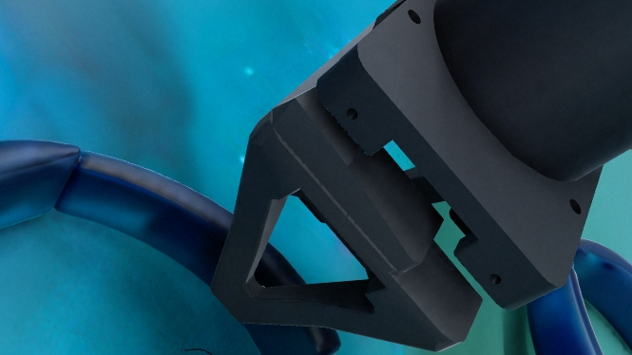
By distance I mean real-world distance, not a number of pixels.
Going straight from the spot at 73,278 to the spot at 222,36 covers 0.15 m.
The image puts the spot at 198,27 at a depth of 0.36 m.
Between the spot at 277,37 and the spot at 488,161, the distance is 0.25 m.
